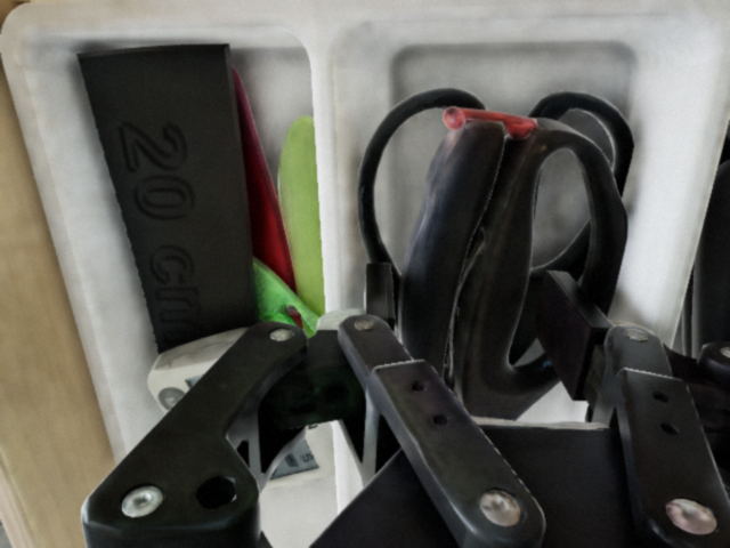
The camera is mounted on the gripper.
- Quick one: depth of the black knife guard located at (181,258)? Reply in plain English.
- It's roughly 7.9 inches from the lens.
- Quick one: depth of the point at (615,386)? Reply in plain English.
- It's roughly 4.1 inches from the lens.
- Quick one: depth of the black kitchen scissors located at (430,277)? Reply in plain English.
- It's roughly 6.1 inches from the lens.
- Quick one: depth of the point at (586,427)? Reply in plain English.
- It's roughly 3.8 inches from the lens.
